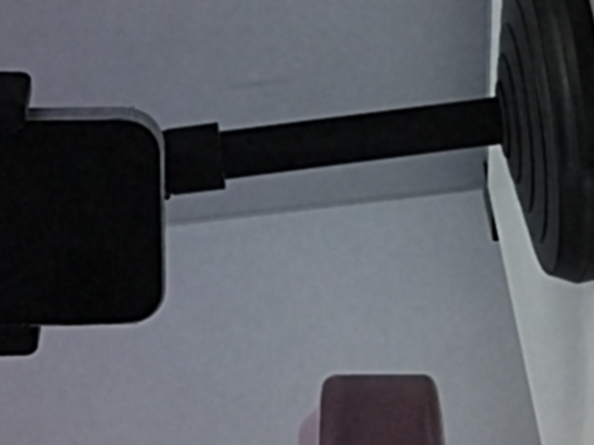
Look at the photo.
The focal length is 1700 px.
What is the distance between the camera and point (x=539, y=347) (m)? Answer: Looks like 0.738 meters.
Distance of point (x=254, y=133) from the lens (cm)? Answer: Somewhere near 55.4 centimeters.
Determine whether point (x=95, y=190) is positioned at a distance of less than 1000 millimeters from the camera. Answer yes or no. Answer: yes
